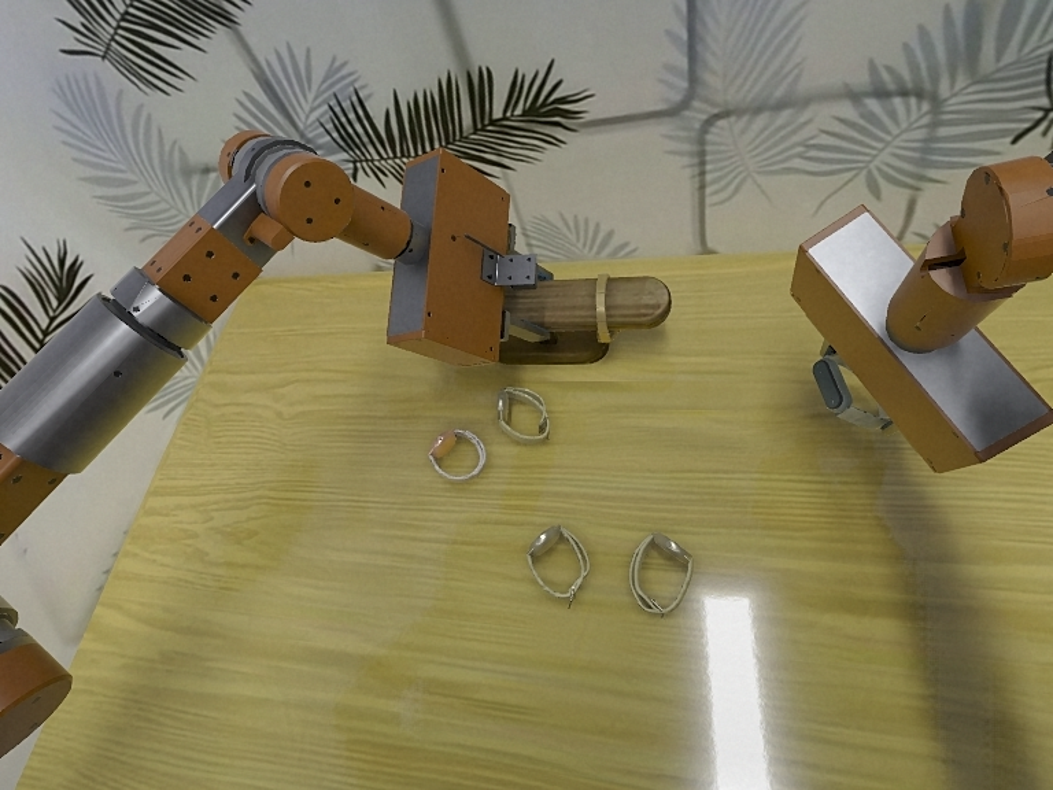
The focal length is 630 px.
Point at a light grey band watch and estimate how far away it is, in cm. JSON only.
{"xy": [834, 387], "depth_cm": 49.1}
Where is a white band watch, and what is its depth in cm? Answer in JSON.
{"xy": [442, 445], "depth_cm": 60.8}
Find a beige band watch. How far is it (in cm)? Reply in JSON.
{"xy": [668, 542], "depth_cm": 49.8}
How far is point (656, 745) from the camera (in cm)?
45.9
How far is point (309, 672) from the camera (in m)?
0.547
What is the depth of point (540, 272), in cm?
61.0
